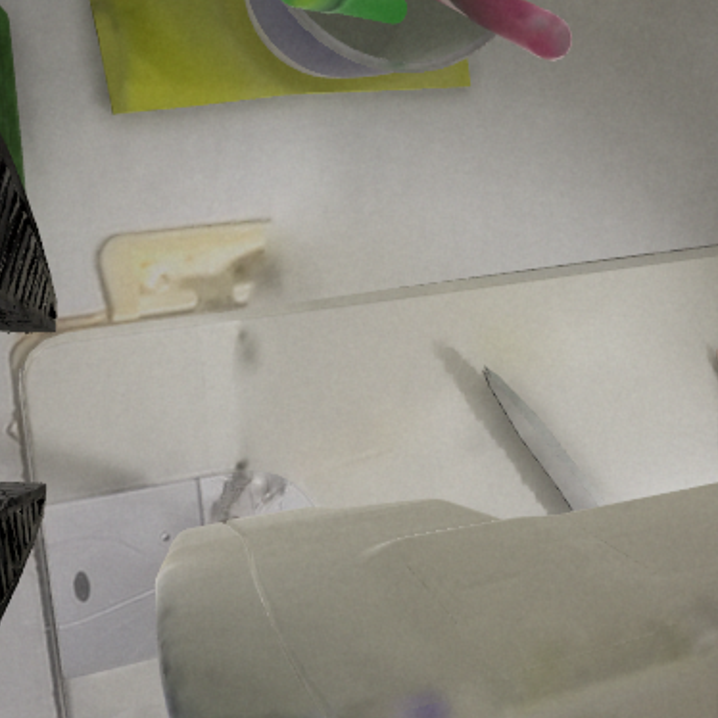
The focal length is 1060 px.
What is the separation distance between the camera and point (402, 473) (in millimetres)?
422

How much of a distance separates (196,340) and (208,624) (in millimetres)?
172

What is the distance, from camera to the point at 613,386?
0.443 meters

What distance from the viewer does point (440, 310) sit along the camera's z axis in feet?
1.370

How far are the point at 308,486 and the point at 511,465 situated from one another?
85mm

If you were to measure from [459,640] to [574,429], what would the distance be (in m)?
0.238

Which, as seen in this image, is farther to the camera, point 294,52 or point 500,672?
point 294,52

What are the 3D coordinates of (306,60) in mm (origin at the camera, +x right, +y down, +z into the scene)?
(-17, -96, 338)

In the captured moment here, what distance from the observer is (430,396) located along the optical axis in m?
0.421

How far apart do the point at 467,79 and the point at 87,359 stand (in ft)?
0.575

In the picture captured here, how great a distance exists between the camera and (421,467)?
42.4 centimetres

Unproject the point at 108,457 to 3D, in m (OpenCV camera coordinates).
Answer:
(-0.088, 0.034, 0.390)

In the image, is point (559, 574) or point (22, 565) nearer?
point (22, 565)

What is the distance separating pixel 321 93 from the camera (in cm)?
39.0

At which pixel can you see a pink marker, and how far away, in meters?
[517,20], 0.275 meters

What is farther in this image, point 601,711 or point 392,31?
point 392,31

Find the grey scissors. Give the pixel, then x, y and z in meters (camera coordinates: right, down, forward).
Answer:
(540,444), at (0.072, 0.034, 0.423)

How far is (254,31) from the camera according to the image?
379mm

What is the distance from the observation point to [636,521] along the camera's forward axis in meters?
0.265
